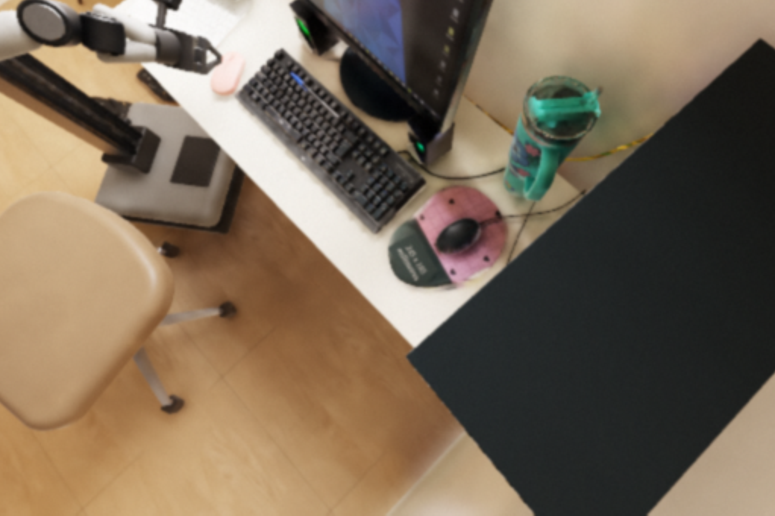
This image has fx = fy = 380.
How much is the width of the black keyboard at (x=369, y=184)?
About 14.7cm across.
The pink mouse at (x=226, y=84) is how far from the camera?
Around 83.4cm.
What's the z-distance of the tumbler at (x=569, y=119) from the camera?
I'd say 54.2cm.
